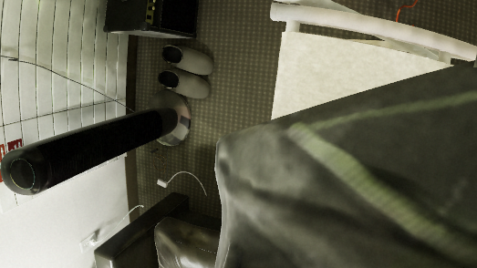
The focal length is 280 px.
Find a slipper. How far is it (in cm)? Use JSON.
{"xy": [188, 63], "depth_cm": 122.9}
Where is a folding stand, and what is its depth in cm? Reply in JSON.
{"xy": [317, 10], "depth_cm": 17.2}
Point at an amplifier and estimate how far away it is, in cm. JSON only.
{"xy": [159, 5], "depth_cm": 92.8}
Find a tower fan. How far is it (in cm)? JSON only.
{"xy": [64, 152], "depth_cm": 71.1}
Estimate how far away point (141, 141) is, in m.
1.097
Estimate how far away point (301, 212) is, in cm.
9.0
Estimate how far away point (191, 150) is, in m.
1.437
